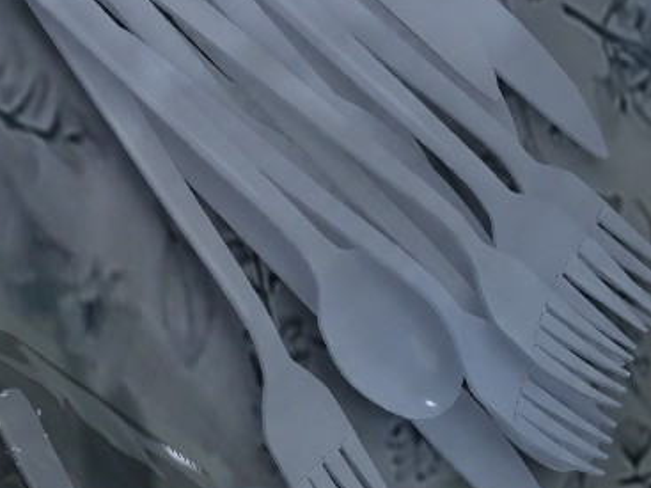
[request] From where this photo was taken, how far away is the white fork at 520,323? (Unit: cm) Tell me briefly.
[reply] Around 101.5 cm.
[request] I want to know how far the surface at 485,300 is from the camera. (Unit: cm) Tell me briefly.
[reply] Somewhere near 100.5 cm.
[request] What's the depth of the white spoon at 375,302 in this frame? (Unit: cm) Tell me briefly.
[reply] Looks like 99.4 cm.
